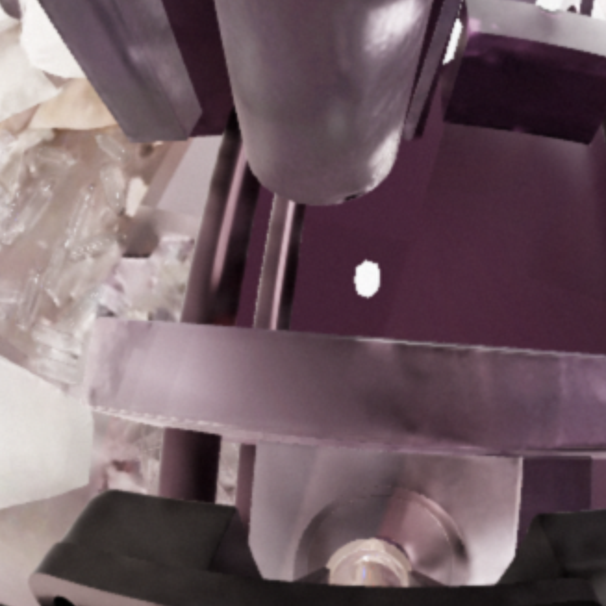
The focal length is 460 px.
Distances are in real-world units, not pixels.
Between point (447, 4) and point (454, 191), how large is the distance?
0.315 metres

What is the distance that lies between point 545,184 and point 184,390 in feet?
1.589

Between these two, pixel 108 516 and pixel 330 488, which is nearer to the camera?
pixel 108 516

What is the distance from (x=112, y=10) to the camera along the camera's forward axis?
0.645 ft

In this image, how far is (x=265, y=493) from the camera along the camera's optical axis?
6.49 inches

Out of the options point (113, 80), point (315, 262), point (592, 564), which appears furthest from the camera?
point (315, 262)

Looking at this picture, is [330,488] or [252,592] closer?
[252,592]

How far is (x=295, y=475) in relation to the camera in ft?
0.543

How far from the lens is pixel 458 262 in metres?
0.466

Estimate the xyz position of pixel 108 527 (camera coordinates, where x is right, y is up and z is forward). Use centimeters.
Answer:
(-2.3, -2.5, 4.5)

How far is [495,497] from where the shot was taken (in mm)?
152

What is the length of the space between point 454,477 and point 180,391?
0.368 feet

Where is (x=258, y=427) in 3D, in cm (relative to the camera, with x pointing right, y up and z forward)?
(-1.8, -4.7, 17.2)

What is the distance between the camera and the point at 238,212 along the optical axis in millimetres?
280

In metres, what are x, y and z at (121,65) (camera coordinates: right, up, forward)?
(-0.111, 0.140, 0.238)

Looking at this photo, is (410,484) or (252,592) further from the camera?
(410,484)

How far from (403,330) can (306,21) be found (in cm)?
36.3

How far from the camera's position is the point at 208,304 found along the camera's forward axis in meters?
0.258

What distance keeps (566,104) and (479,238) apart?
197 millimetres

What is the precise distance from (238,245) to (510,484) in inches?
7.82

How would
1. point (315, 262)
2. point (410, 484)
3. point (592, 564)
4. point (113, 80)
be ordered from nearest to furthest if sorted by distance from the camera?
1. point (592, 564)
2. point (410, 484)
3. point (113, 80)
4. point (315, 262)

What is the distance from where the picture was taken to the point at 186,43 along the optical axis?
0.256 meters

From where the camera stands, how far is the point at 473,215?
48.2cm
